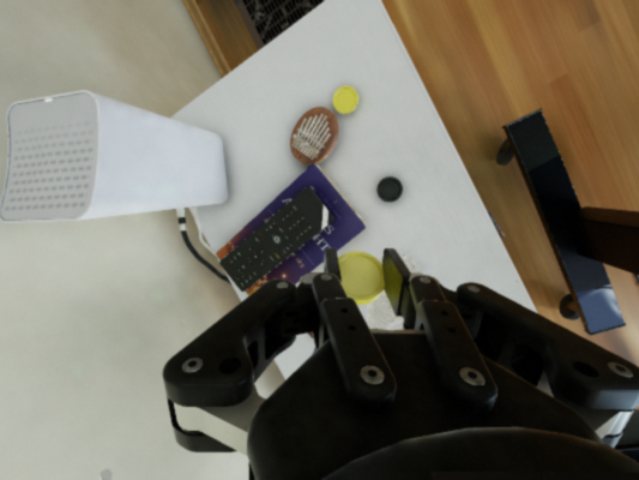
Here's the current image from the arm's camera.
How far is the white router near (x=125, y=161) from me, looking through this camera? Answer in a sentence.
In this image, the depth of the white router near (x=125, y=161) is roughly 0.249 m.
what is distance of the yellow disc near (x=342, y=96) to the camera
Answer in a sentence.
From the lens, the yellow disc near (x=342, y=96) is about 0.365 m away.
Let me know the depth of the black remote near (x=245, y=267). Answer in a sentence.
The estimated depth of the black remote near (x=245, y=267) from the camera is 0.379 m.
